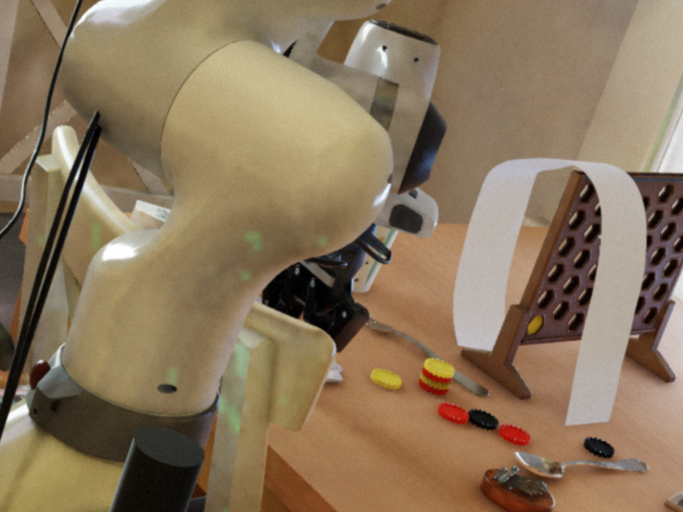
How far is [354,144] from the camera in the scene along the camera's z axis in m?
1.03

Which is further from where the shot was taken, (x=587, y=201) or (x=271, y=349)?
(x=587, y=201)

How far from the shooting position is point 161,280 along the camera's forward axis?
42.94 inches

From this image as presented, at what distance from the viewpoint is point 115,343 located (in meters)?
1.11

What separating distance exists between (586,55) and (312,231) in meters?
1.53

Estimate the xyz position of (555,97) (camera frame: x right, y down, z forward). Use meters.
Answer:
(0.319, -0.237, 2.537)

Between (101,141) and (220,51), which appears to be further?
(101,141)

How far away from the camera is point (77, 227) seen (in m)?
1.53

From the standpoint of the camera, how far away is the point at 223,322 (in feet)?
3.67

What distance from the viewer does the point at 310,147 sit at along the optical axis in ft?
3.35

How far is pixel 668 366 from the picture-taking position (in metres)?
2.00

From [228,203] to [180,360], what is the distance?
0.420ft

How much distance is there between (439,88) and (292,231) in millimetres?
1717

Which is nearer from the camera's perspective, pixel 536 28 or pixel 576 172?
pixel 576 172

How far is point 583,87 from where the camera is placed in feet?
8.18

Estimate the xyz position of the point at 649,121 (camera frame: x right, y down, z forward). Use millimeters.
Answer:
(431, -188, 2377)

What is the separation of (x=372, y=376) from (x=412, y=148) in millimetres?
359
